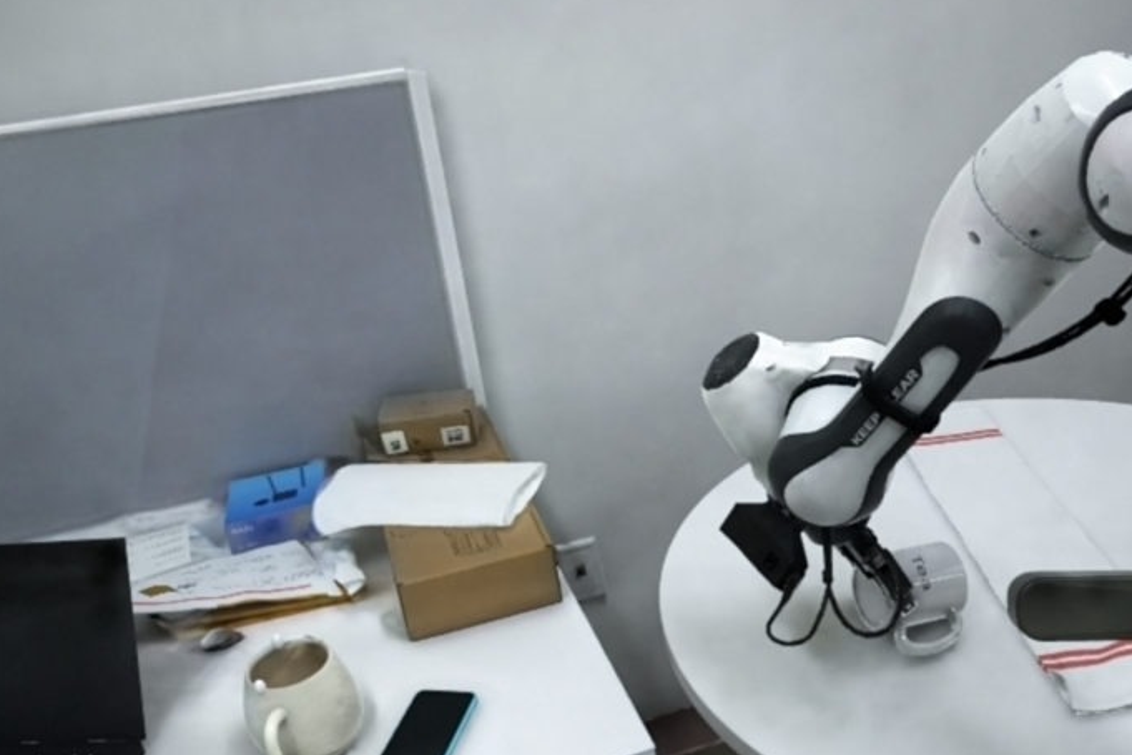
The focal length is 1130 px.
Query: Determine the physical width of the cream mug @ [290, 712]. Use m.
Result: 0.11
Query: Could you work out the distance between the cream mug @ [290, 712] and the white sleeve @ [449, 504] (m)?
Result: 0.38
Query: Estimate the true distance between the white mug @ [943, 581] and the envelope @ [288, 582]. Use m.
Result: 0.77
